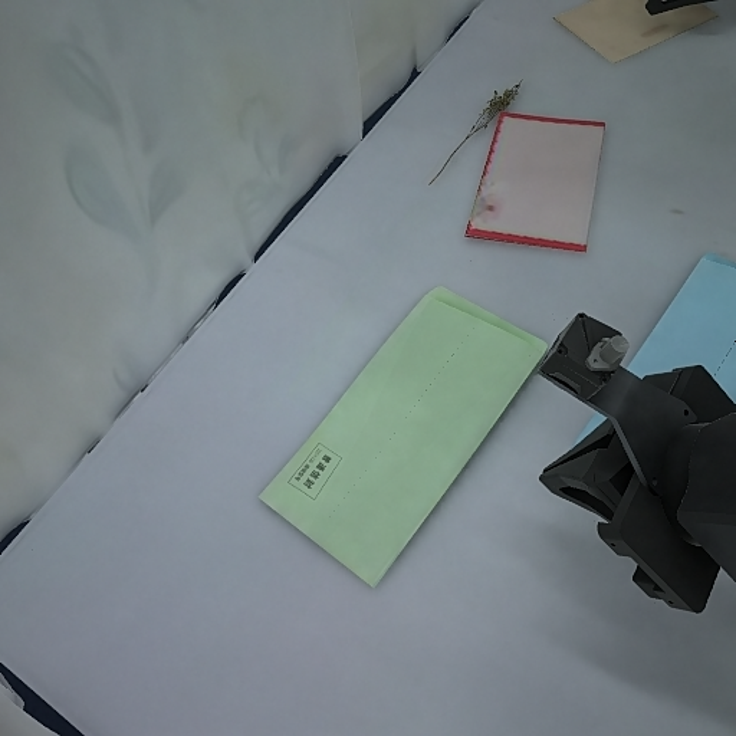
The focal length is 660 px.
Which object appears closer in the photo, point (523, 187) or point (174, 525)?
point (174, 525)

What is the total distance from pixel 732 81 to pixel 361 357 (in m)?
0.48

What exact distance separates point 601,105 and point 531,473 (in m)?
0.41

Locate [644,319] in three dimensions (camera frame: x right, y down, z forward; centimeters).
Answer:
(22.2, -3.9, 53.0)

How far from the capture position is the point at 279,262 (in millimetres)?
609

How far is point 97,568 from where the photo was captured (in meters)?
0.47

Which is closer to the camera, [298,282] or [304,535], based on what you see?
[304,535]

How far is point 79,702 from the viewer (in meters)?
0.43

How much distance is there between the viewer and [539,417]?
1.626ft

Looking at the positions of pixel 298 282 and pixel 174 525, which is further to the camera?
pixel 298 282

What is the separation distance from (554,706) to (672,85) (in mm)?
598

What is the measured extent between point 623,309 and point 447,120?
0.939 feet

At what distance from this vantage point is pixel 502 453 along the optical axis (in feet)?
1.59

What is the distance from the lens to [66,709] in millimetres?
426

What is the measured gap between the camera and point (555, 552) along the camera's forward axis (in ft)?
1.45

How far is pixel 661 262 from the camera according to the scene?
558mm

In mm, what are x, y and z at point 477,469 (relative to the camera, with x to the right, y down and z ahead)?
(80, 73, 480)
